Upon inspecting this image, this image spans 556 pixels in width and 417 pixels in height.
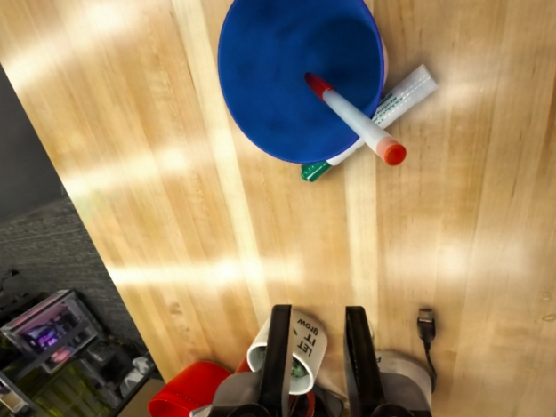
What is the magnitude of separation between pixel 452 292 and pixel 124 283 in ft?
1.512

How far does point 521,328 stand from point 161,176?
38.8 cm

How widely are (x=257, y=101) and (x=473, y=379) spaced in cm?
34.1

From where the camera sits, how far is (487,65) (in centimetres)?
17.4

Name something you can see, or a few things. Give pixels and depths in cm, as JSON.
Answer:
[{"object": "black usb cable", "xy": [423, 320], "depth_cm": 26.9}, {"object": "white pen", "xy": [372, 138], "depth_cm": 10.7}, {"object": "white marker", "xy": [421, 84], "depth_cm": 18.0}]

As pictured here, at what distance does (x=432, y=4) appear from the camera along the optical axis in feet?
0.573

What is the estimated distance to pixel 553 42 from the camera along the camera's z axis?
156mm

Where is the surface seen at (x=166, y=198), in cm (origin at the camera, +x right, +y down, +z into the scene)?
(-12.5, -1.1, 35.7)

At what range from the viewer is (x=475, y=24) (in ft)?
0.554

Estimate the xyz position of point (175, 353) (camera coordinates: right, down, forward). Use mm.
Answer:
(-171, 250, 524)

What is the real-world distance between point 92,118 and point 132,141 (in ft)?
0.170

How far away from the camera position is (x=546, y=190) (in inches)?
7.33

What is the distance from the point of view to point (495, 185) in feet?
0.653

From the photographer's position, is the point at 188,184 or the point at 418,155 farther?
the point at 188,184

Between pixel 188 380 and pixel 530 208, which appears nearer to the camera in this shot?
pixel 530 208

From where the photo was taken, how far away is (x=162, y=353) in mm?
545

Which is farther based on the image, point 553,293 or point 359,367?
point 553,293

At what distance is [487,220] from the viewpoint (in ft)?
0.693
